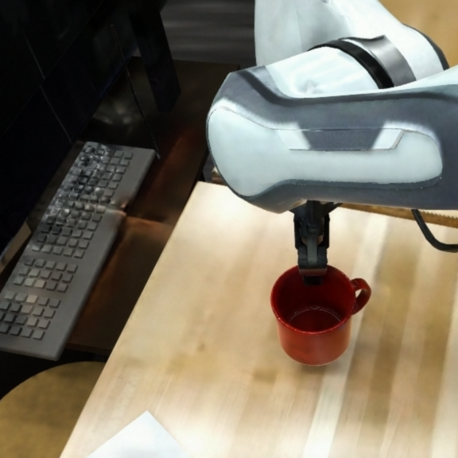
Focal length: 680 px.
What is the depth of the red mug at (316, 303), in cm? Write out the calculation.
Physical size ≈ 11.0 cm
Edge pixels: (291, 358), (333, 266)
Size in the image = √((333 - 291)² + (358 - 266)²) = 101 px
Distance = focal length · physical size / size in the image = 680 · 11.0 / 101 = 74.1 cm
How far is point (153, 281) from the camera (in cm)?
88.0
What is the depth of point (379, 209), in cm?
94.7
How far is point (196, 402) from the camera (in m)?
0.770
